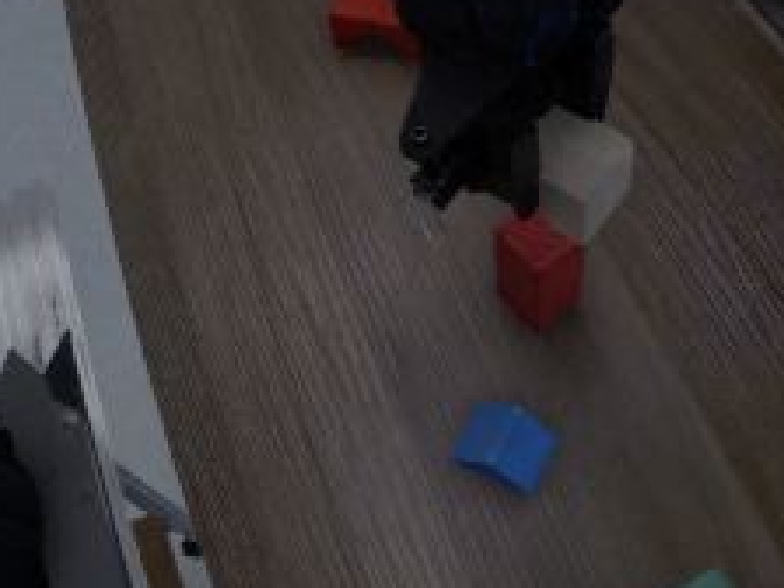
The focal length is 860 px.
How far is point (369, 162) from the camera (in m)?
0.442
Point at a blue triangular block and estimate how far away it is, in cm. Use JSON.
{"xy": [498, 449], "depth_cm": 35.7}
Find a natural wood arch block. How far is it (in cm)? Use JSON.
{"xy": [600, 152], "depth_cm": 25.9}
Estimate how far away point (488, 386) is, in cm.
38.9
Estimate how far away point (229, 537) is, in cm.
37.4
